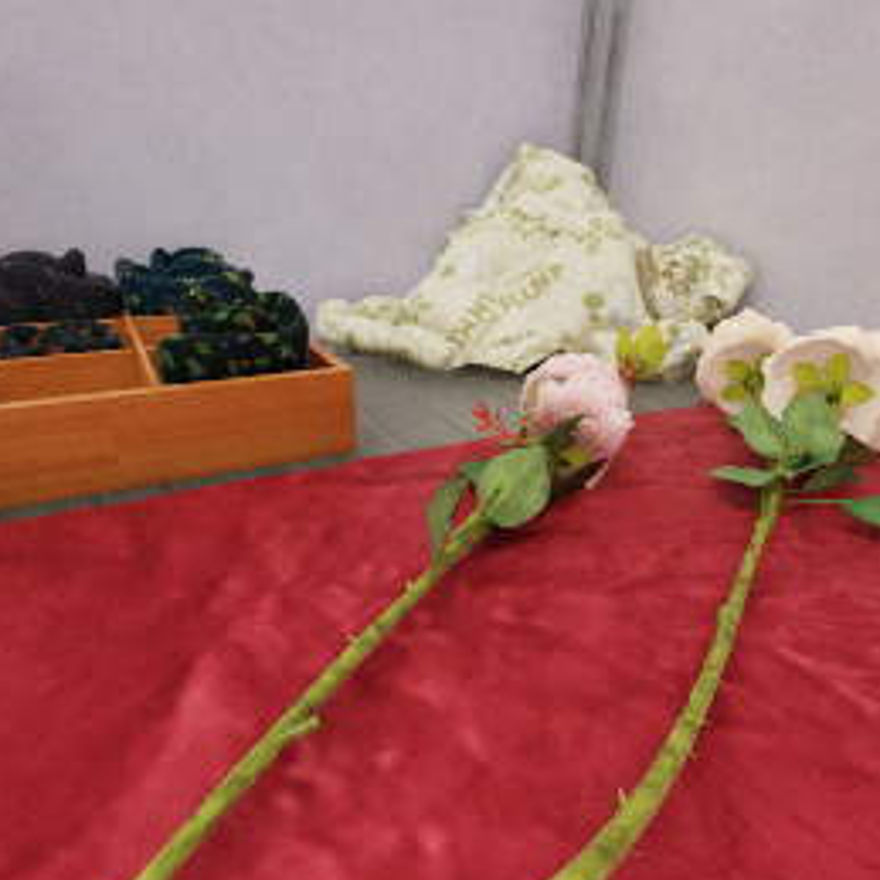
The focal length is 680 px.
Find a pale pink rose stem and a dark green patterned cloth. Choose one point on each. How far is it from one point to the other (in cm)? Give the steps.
Pale pink rose stem: pixel (572, 399), depth ≈ 28.4 cm
Dark green patterned cloth: pixel (236, 344), depth ≈ 30.2 cm
Difference across the image ≈ 14.9 cm
Depth difference = 30.2 - 28.4 = 1.8 cm
Straight-line distance = sqrt(difference across the image^2 + depth difference^2) = sqrt(14.9^2 + 1.8^2) = 15.0 cm
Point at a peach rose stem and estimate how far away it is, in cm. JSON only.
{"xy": [742, 365], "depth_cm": 37.7}
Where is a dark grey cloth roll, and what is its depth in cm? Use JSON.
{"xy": [8, 287], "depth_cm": 40.9}
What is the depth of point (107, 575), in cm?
23.0
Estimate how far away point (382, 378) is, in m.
0.46
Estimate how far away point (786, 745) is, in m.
0.17
